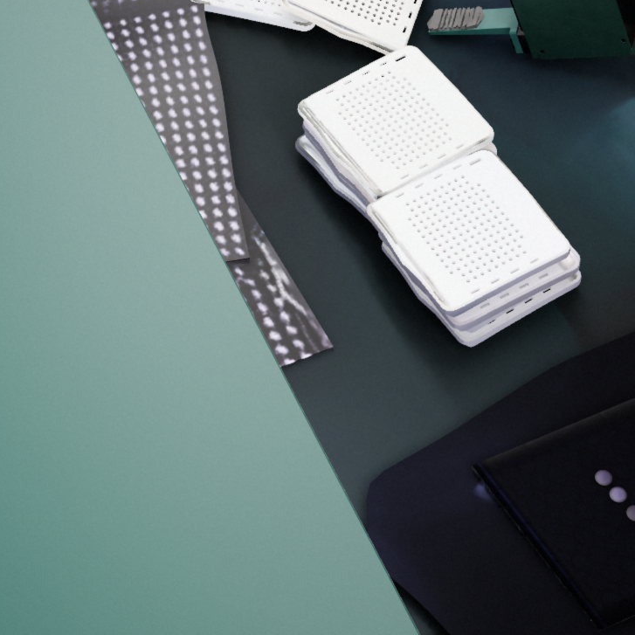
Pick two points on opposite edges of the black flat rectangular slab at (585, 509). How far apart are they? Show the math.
Actual size ≈ 15.1 cm
Opposite edges: (553, 431), (630, 617)
Apparent size = √((630 − 553)² + (617 − 431)²) = 201 px
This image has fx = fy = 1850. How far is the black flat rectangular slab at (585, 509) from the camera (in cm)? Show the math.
Distance = focal length × actual size ÷ apparent size = 1850 × 15.1 ÷ 201 = 139.0 cm
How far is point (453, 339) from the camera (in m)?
1.46
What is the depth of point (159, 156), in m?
0.85
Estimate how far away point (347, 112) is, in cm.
149.8
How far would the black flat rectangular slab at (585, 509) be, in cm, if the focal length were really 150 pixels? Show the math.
Distance = focal length × actual size ÷ apparent size = 150 × 15.1 ÷ 201 = 11.3 cm
